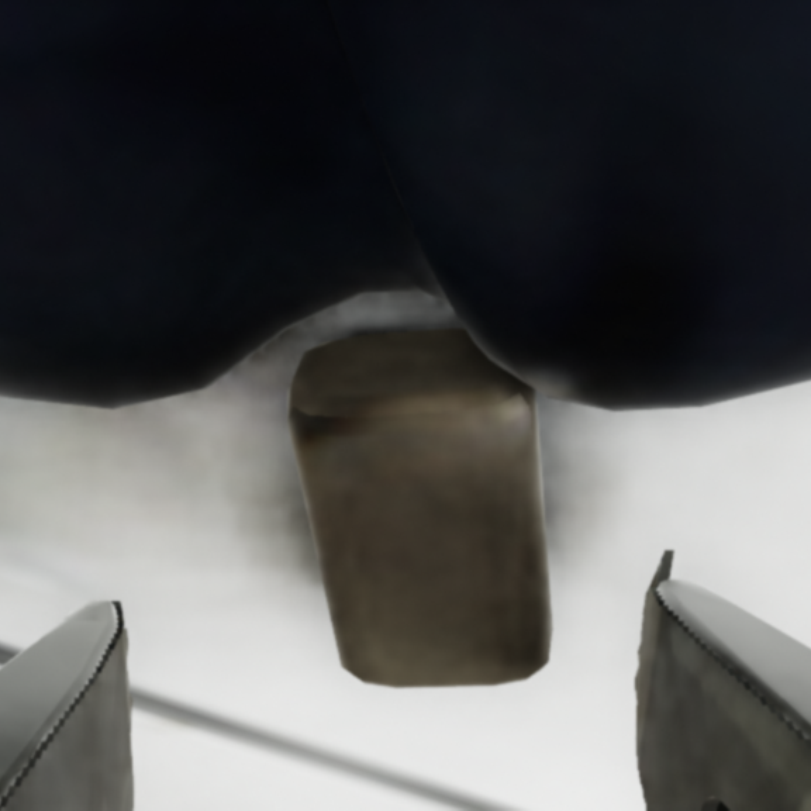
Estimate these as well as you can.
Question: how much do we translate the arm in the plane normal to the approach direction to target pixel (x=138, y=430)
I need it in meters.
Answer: 0.022 m left, 0.014 m up

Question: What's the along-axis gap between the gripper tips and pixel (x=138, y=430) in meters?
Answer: approx. 0.014 m

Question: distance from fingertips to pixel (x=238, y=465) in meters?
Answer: approx. 0.021 m

